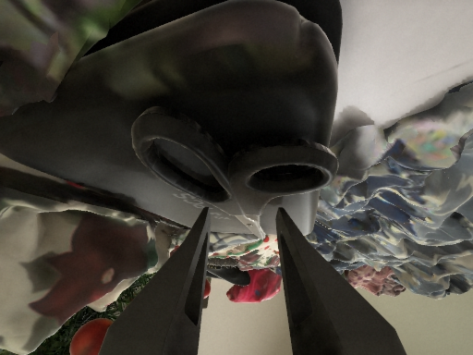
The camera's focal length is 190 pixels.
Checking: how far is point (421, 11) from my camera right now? Depth: 6.7 centimeters.
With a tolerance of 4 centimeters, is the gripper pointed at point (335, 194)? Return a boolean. False
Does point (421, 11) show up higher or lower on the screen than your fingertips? Point (421, 11) is higher in the picture.
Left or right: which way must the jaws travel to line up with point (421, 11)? Point (421, 11)? right.
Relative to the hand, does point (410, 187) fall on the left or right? For point (410, 187), it's right.
